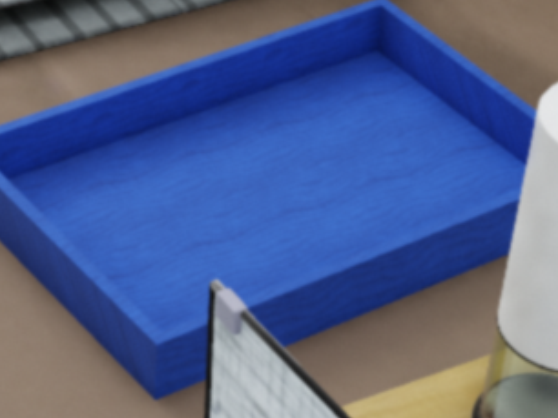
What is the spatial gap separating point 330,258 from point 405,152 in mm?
120

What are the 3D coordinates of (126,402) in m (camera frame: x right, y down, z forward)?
(-0.082, 0.104, 1.330)

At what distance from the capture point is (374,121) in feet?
5.09

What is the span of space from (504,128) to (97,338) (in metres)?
0.31

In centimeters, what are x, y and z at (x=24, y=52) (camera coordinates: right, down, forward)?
(-16.5, -10.1, 159.8)

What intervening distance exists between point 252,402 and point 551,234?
0.469 ft

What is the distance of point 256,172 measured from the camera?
1500 mm

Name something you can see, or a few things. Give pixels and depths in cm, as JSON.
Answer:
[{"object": "box", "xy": [234, 172], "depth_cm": 149.9}]

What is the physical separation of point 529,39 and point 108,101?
312 millimetres

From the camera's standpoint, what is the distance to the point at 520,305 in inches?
40.80

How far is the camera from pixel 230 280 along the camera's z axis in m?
1.41

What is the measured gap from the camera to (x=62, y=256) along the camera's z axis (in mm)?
1372

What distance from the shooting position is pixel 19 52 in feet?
5.24

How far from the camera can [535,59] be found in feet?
5.34

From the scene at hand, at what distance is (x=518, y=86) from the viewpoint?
159.9cm
